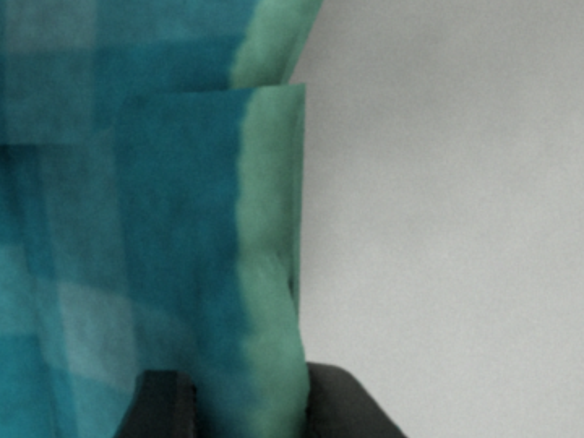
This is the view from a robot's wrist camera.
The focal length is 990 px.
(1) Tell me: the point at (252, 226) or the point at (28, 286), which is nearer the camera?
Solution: The point at (252, 226)
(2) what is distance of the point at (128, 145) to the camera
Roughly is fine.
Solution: 0.13 m
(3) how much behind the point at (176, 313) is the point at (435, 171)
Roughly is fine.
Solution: 0.07 m
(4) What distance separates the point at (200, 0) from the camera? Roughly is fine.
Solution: 0.13 m
